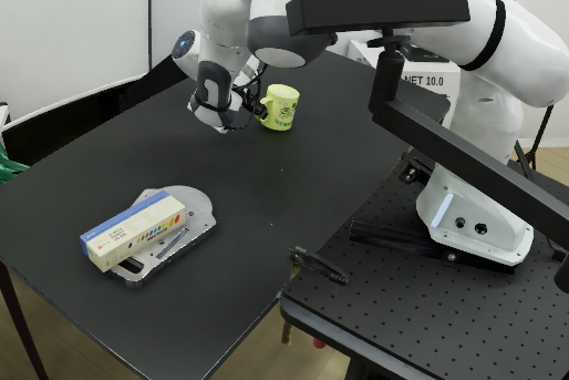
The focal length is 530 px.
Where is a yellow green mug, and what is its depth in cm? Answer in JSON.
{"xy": [277, 99], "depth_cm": 130.5}
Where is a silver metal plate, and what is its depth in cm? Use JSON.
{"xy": [196, 224], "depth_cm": 103.7}
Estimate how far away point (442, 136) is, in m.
0.444
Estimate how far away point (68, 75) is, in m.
1.904
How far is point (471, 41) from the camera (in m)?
0.649
